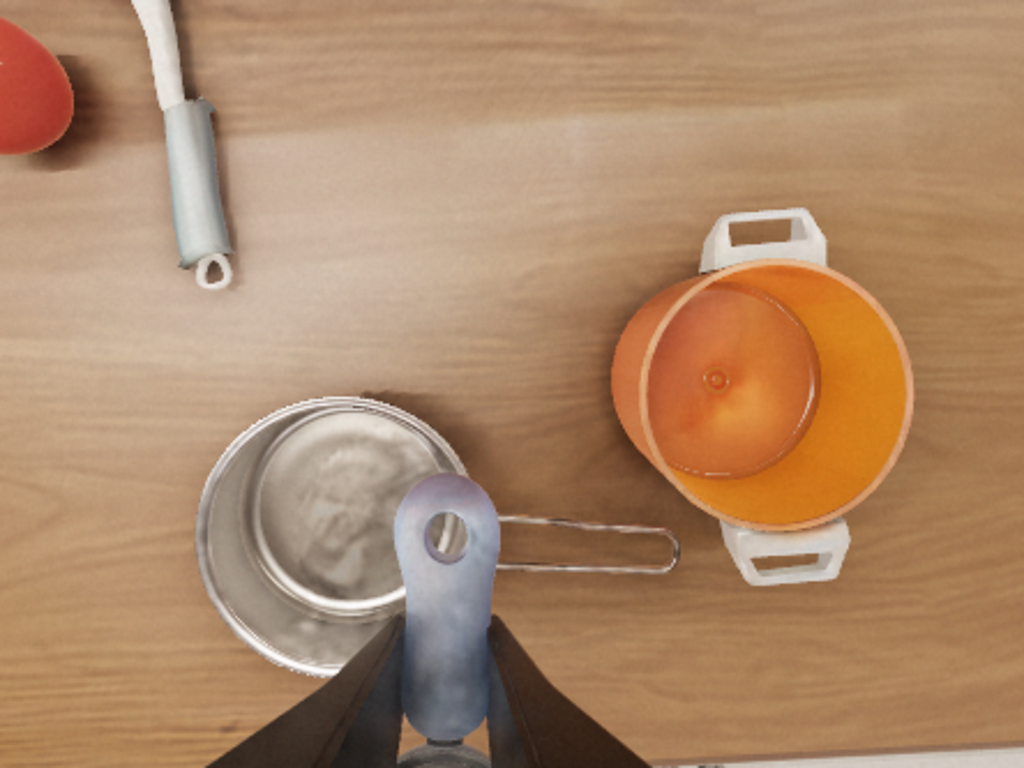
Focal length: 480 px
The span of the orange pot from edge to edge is 3.4 in.
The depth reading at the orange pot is 7.3 in.
